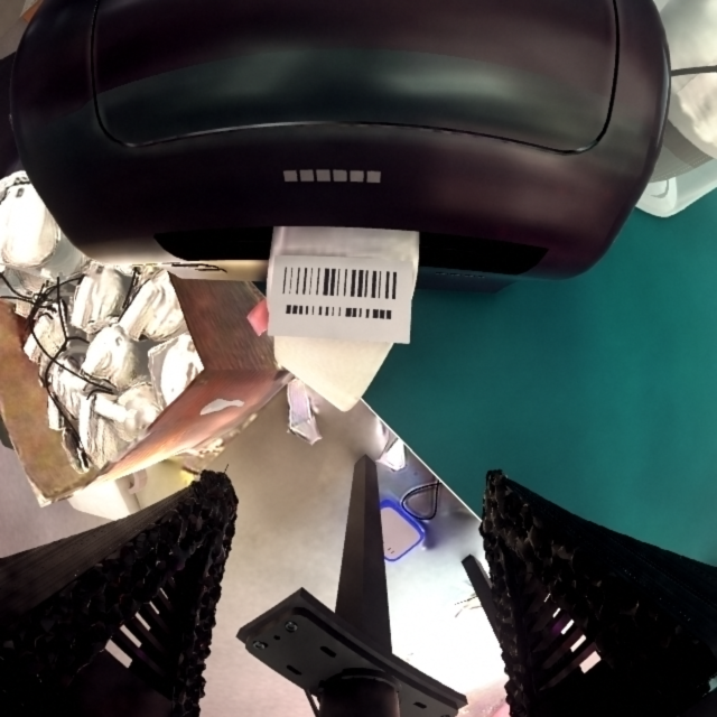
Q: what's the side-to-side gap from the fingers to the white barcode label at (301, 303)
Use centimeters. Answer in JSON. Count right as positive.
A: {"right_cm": -2.3}
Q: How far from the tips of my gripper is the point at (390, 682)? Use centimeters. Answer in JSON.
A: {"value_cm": 23.8}
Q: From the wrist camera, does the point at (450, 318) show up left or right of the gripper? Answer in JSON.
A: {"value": "right"}
